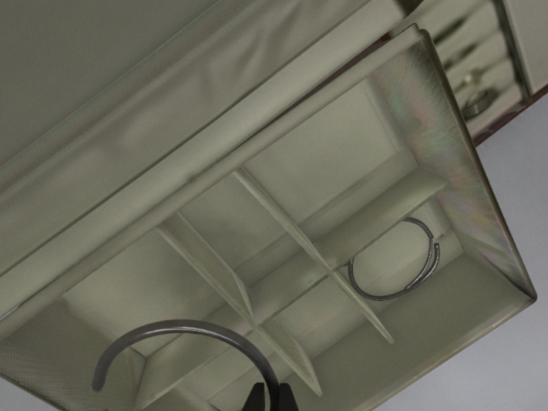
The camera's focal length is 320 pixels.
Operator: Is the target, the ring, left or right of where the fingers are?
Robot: right
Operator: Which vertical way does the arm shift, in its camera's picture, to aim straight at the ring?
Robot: up
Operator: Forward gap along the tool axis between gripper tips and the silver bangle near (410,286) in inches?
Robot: 4.9
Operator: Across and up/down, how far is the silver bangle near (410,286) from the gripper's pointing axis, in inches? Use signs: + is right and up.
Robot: [4.0, -1.5]
